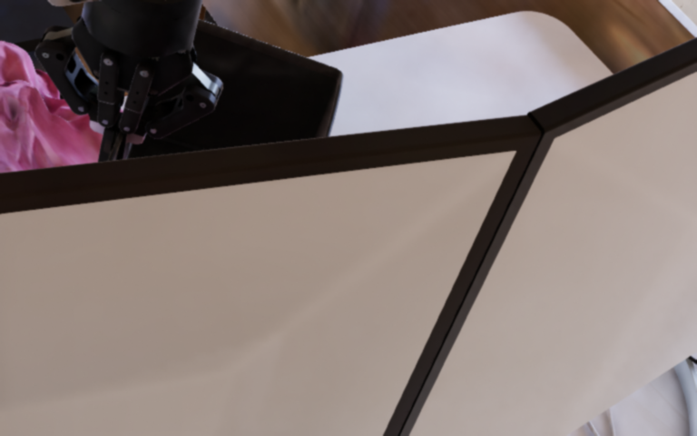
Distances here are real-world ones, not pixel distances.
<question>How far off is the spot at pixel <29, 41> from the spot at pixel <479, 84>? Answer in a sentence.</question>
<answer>The spot at pixel <479, 84> and the spot at pixel <29, 41> sit about 0.522 meters from each other.</answer>
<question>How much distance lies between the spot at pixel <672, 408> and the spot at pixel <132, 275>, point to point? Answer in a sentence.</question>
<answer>The Euclidean distance from the spot at pixel <672, 408> to the spot at pixel <132, 275> measures 0.809 meters.</answer>
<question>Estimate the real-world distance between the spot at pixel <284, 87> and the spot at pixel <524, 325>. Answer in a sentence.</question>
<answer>Going straight from the spot at pixel <284, 87> to the spot at pixel <524, 325> covers 0.415 meters.</answer>
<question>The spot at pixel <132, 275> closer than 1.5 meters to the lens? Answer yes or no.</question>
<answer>yes</answer>
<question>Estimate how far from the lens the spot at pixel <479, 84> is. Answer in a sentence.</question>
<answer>The image puts the spot at pixel <479, 84> at a depth of 1.556 meters.</answer>
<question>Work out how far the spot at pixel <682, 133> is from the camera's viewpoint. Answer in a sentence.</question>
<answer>The spot at pixel <682, 133> sits 0.734 meters from the camera.</answer>
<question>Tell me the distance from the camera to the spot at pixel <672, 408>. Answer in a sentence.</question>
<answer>The spot at pixel <672, 408> sits 1.295 meters from the camera.</answer>
